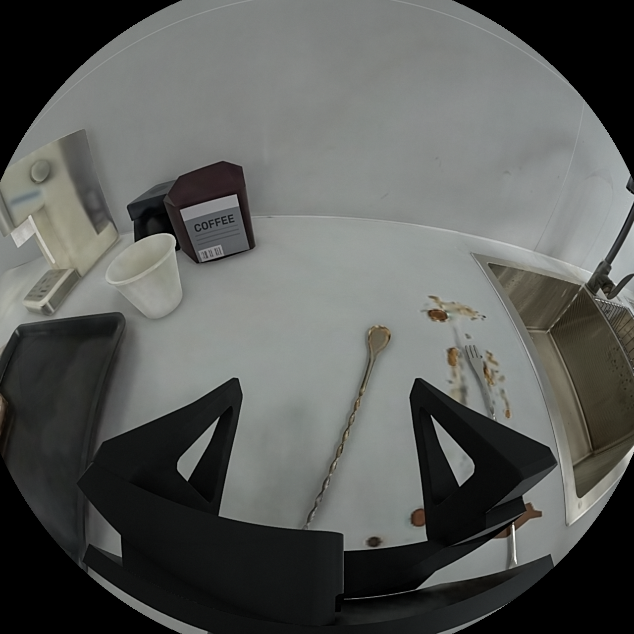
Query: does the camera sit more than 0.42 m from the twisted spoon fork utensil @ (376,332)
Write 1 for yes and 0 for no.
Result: 0
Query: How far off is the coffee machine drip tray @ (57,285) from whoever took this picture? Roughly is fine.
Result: 0.25 m
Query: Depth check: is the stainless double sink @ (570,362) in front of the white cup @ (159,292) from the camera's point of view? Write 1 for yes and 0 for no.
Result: 0
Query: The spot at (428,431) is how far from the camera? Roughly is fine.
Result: 0.09 m
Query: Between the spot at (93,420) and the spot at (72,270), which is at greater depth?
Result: The spot at (72,270)
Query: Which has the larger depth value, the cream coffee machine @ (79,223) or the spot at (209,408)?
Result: The cream coffee machine @ (79,223)
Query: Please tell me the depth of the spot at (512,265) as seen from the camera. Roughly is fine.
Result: 0.33 m
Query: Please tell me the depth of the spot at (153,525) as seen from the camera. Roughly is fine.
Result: 0.03 m
